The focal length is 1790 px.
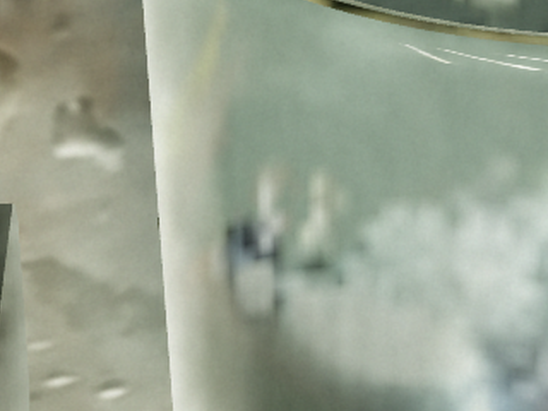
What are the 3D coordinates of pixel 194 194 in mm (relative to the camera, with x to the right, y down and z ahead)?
(-7, -1, 148)

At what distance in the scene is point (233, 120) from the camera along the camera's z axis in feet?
0.452

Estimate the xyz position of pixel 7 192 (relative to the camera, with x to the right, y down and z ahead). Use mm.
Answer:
(-31, -1, 208)

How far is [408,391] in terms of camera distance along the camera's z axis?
0.456ft

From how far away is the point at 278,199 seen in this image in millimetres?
137

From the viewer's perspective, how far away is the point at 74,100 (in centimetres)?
20.3

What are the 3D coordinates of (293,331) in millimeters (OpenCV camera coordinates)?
(2, 10, 143)

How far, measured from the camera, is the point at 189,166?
14.8 cm

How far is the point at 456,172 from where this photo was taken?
12.6 centimetres

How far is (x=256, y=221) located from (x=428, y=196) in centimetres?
1.8

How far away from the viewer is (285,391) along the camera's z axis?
5.81 inches

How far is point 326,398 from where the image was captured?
14.4cm

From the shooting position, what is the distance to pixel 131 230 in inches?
8.43
